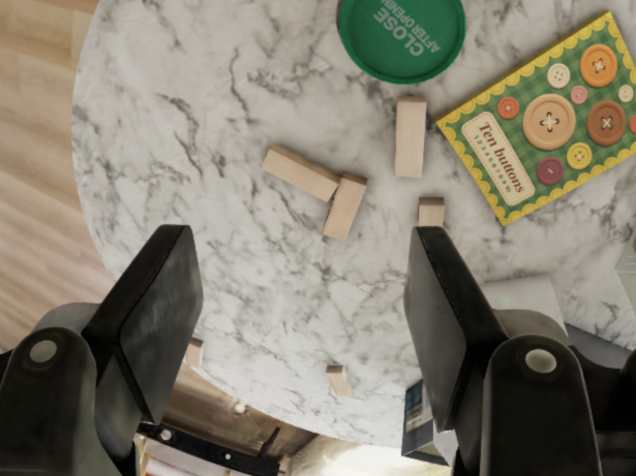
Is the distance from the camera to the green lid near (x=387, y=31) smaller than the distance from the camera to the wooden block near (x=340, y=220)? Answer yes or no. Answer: Yes
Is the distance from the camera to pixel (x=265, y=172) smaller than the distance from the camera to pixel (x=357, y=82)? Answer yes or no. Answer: No
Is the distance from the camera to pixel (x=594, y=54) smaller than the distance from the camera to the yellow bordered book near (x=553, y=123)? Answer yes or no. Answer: Yes
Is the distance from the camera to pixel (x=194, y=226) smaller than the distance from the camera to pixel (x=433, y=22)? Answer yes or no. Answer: No
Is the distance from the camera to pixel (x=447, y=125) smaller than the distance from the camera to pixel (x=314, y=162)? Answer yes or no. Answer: Yes
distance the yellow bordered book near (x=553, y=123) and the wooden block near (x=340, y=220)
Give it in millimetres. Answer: About 230 millimeters
